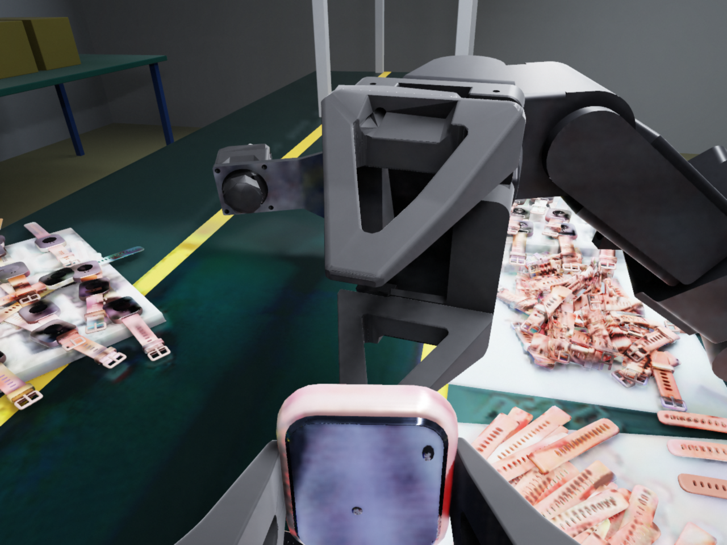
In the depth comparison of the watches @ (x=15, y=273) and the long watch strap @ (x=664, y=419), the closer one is the long watch strap.
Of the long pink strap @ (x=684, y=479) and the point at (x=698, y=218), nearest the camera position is the point at (x=698, y=218).
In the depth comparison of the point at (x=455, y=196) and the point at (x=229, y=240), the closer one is the point at (x=455, y=196).
